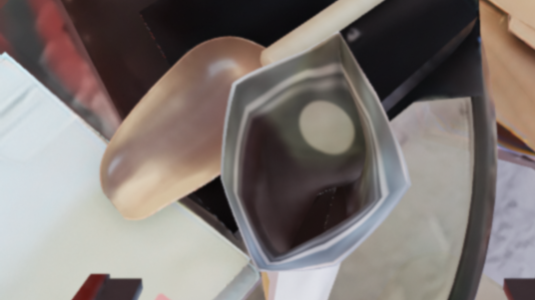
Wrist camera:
How far is the open pouch located at (x=283, y=146) from the end effector fingertips? Answer in a sentence. -> The distance separating the open pouch located at (x=283, y=146) from the fingertips is 10.3 cm.
how far from the surface at (x=35, y=123) are the gripper tips right now
Reply in plain English. -> Straight-line range from the fingertips to the surface at (x=35, y=123): 27.2 cm.
